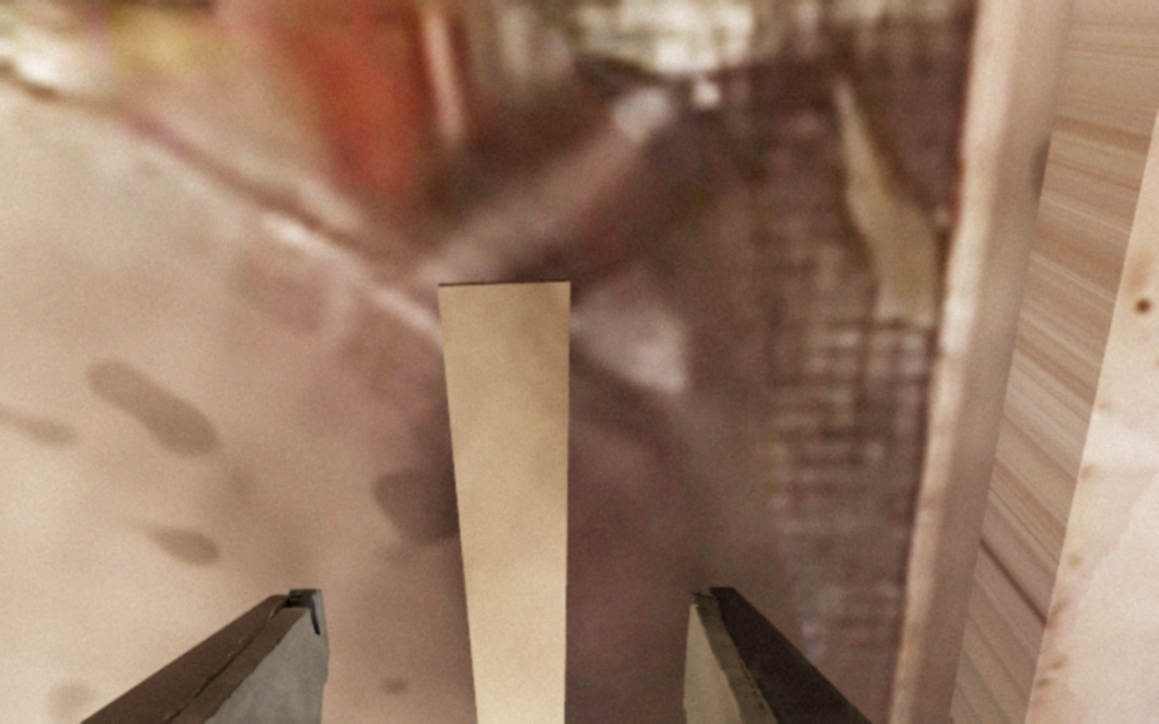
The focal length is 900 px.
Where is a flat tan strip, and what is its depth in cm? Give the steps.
Pixel: (495, 359)
Opposite edges: (457, 501), (567, 501)
Size in the image = 567 − 457 = 110 px
Actual size ≈ 1.1 cm
Distance from the camera = focal length × actual size ÷ size in the image = 900 × 1.1 ÷ 110 = 9.0 cm
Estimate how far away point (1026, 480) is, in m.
0.086
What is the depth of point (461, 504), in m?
0.090
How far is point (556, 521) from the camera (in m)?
0.091
